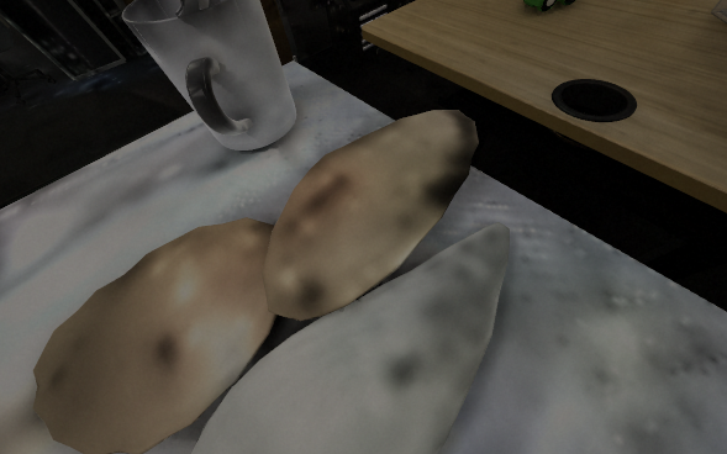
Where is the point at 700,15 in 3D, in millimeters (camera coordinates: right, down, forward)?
(550, -348, 426)

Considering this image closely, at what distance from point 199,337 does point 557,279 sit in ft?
0.527

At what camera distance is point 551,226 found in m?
0.134

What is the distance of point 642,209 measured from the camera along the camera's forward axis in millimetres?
323

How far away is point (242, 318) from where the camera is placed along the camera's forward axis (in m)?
0.105

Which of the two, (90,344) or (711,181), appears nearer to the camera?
(90,344)

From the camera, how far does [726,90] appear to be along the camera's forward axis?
33.3cm

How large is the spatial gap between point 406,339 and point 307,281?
0.047m

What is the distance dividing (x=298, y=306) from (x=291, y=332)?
0.023 m

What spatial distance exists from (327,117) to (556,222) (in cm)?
16.6

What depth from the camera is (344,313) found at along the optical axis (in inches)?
4.17

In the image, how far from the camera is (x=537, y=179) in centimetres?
137.9

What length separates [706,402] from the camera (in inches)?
3.75

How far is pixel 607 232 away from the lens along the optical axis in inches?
46.95

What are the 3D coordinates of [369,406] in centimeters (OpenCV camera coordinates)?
(0.2, 6.0, 8.6)

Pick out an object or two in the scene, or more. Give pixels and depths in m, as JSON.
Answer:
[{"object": "grey utensil", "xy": [188, 5], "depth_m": 0.109}, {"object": "white mug", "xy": [220, 42], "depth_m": 0.124}]

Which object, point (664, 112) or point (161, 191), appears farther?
point (664, 112)

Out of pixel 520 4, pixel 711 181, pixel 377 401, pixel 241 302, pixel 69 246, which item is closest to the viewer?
pixel 377 401
